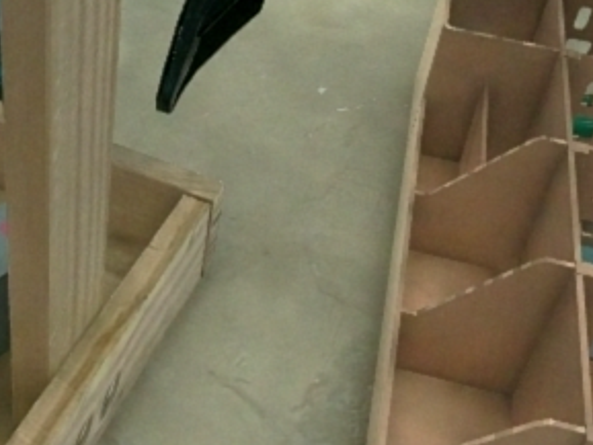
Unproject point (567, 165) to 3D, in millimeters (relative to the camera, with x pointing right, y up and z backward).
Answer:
(121, 26, -445)

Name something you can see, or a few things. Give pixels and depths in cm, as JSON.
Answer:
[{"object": "orange compartment basket", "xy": [481, 263], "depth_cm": 50.9}]

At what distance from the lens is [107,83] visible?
0.991 ft

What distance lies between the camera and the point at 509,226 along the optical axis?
1.606ft

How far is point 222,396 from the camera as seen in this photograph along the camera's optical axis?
427 millimetres

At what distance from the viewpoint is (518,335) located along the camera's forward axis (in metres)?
0.424

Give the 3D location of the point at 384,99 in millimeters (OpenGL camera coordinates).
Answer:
(55, 79, -610)

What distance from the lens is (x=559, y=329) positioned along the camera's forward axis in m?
0.398

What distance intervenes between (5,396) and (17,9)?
207mm

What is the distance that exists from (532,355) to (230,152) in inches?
8.24

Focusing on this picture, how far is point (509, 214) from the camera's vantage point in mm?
484

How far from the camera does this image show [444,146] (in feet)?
1.849

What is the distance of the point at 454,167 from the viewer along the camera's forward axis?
567 mm
